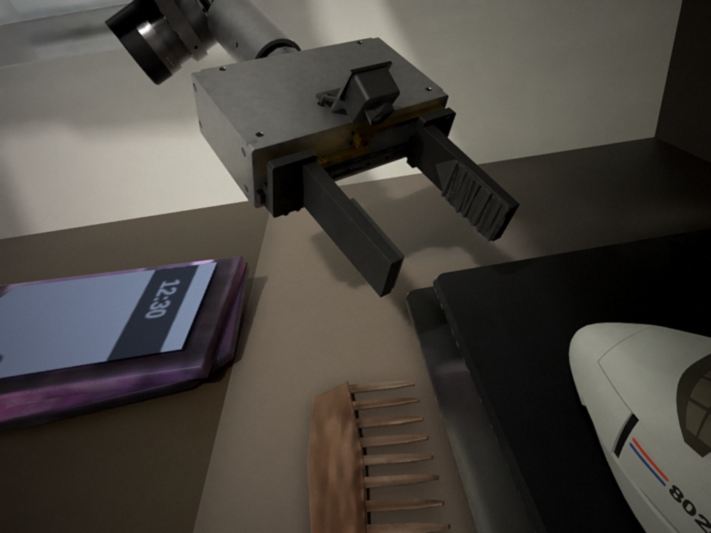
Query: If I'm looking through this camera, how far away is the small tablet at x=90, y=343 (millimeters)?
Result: 314 mm
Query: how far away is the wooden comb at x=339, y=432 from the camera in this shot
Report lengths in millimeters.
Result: 247 mm
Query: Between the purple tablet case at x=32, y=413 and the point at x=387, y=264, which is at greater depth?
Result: The purple tablet case at x=32, y=413
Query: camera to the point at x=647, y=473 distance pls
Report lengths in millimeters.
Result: 142 mm
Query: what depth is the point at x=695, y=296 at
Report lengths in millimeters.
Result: 271 mm
